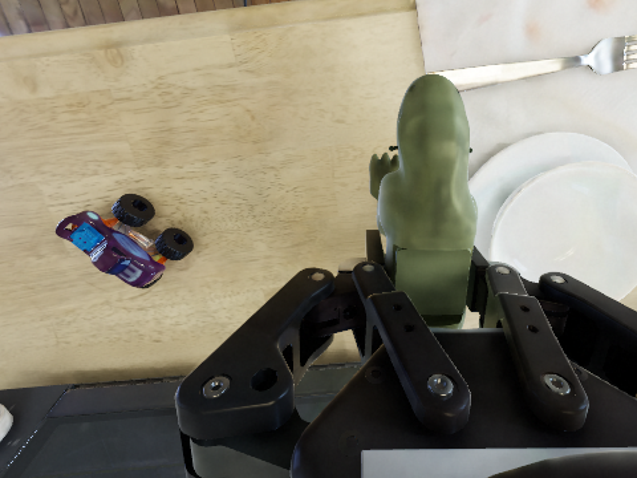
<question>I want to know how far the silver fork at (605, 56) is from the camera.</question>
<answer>19.6 centimeters from the camera.</answer>
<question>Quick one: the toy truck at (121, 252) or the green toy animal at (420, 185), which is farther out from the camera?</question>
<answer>The toy truck is the farther one.</answer>
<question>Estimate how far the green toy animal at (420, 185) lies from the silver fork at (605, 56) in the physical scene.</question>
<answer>I get 23.6 centimeters.</answer>
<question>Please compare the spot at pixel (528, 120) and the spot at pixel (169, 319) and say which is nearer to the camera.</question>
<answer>The spot at pixel (528, 120) is nearer.</answer>
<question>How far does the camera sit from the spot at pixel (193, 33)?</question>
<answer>Looks like 24.2 centimeters.</answer>
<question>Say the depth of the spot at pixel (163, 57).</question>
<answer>About 25.1 centimeters from the camera.</answer>
